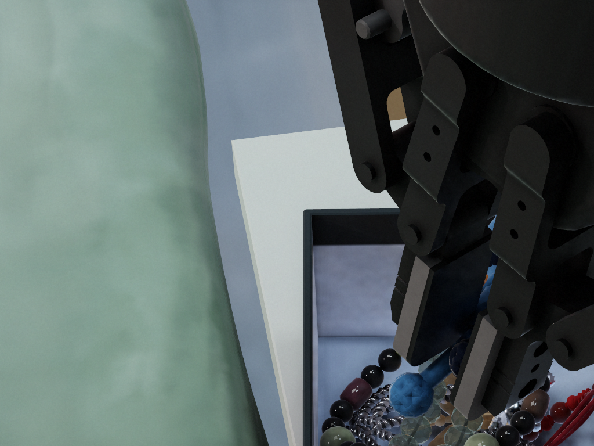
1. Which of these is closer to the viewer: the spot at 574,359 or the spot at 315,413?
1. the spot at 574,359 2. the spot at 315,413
1
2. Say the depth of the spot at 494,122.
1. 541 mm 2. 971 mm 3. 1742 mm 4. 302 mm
1
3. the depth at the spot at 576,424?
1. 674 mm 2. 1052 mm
1
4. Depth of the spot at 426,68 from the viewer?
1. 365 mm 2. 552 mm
2
